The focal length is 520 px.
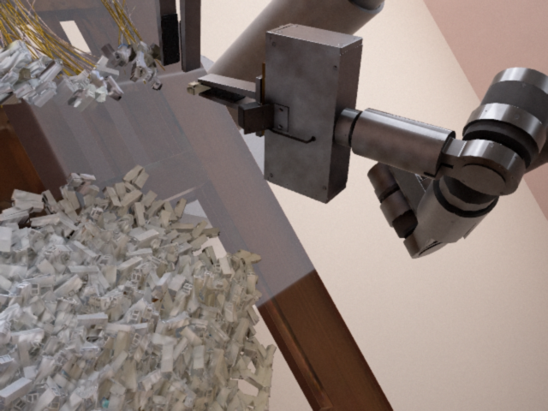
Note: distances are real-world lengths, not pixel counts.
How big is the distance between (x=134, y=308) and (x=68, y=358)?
0.270 feet

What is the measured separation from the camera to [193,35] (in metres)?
0.535

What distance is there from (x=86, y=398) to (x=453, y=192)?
407 mm

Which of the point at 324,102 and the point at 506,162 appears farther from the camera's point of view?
the point at 324,102

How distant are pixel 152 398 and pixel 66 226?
7.81 inches

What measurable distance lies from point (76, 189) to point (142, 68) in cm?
20.0

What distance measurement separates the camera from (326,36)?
484 millimetres

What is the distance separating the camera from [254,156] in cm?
147.2

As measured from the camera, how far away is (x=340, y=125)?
0.496m

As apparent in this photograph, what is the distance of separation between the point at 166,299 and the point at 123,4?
417mm

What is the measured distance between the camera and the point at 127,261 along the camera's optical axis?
0.560 metres

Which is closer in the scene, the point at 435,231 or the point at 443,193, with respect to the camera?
the point at 443,193

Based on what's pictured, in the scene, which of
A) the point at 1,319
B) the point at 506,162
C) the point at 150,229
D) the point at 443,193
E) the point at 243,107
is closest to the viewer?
the point at 506,162

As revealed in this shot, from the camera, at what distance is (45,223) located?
532mm

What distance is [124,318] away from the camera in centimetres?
52.3

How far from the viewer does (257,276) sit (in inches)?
26.59

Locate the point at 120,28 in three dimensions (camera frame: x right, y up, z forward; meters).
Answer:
(-0.206, 0.238, 0.692)

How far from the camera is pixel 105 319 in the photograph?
0.504 meters

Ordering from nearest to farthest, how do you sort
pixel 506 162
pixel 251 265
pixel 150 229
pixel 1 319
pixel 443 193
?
pixel 506 162, pixel 1 319, pixel 443 193, pixel 150 229, pixel 251 265

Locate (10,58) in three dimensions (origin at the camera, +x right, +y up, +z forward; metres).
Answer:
(-0.279, 0.156, 0.546)

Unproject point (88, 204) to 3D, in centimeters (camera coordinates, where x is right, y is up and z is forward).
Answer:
(-20.6, 0.1, 57.2)

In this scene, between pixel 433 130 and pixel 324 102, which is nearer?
pixel 433 130
